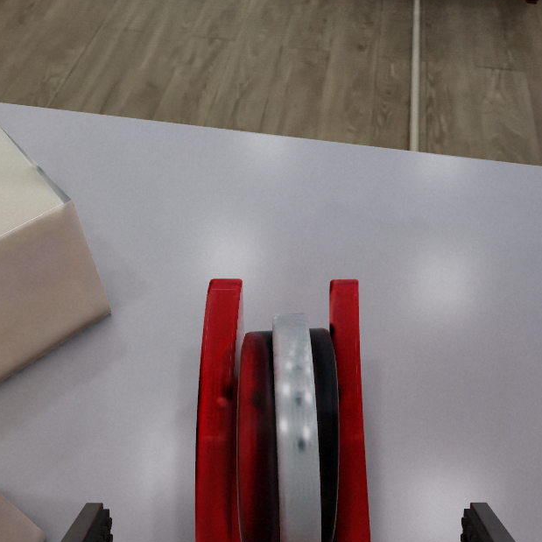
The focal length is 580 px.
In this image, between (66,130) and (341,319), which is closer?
(341,319)

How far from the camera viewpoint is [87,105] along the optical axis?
1777 mm

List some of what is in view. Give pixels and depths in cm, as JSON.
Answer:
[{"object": "tape roll", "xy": [271, 492], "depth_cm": 17.2}]

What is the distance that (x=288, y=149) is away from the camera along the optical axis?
0.406 m

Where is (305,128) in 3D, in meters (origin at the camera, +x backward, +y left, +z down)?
(-1.717, -0.101, -0.422)

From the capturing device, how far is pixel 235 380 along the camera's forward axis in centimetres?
22.2

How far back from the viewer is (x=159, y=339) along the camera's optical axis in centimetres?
31.5

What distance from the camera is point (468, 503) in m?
0.265

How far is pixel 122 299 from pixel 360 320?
134 mm

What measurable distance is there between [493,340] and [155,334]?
18.3 cm

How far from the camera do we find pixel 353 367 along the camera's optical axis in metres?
0.213

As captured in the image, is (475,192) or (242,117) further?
(242,117)

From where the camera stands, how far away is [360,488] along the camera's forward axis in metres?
0.203

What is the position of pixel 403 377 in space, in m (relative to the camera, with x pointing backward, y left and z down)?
(-0.302, -0.068, 0.055)

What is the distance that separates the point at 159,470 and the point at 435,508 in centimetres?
12.7

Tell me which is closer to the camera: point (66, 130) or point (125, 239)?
point (125, 239)

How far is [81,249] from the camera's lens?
0.279m

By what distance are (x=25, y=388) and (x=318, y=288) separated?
0.536 feet
